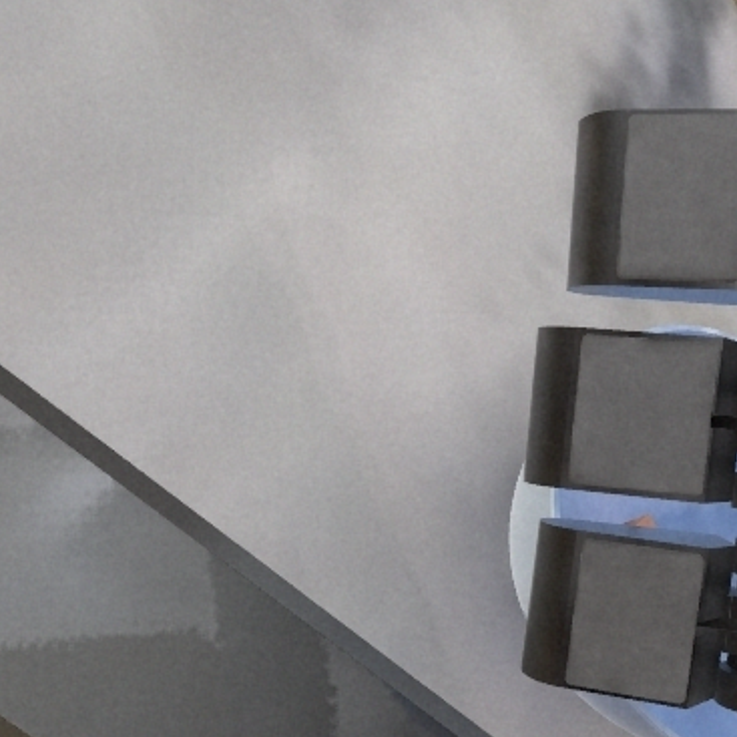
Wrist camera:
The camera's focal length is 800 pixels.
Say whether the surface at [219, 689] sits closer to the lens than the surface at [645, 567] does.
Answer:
No
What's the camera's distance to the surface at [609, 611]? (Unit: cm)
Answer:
Around 13.1cm
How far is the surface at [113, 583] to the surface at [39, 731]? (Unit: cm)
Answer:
Around 4.5cm
